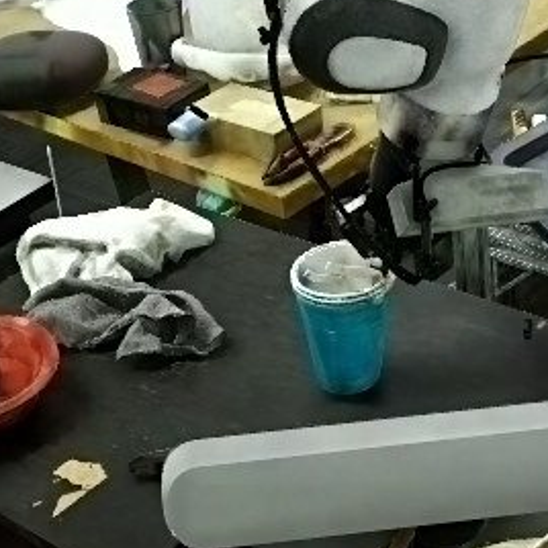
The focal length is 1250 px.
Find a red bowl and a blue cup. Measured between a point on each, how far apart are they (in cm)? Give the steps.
Red bowl: pixel (21, 375), depth ≈ 124.8 cm
Blue cup: pixel (354, 350), depth ≈ 114.3 cm
Difference in the image plane ≈ 32.9 cm
Depth difference = 124.8 - 114.3 = 10.5 cm
Straight-line distance = sqrt(difference in the image plane^2 + depth difference^2) = sqrt(32.9^2 + 10.5^2) = 34.5 cm
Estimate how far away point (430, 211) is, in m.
0.95
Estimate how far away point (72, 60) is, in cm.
171.9
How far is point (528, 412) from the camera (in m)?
0.39
